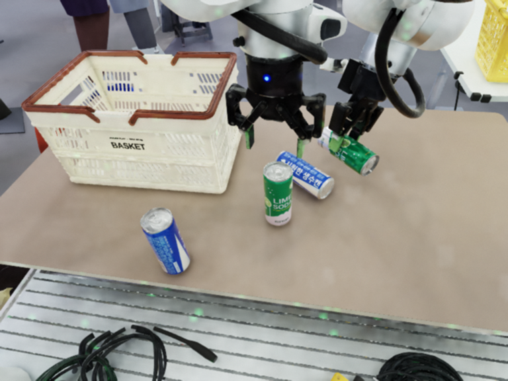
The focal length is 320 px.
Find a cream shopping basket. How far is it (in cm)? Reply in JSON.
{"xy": [198, 157], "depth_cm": 63.6}
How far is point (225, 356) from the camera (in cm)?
60.0
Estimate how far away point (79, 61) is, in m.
0.741
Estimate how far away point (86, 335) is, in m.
0.643
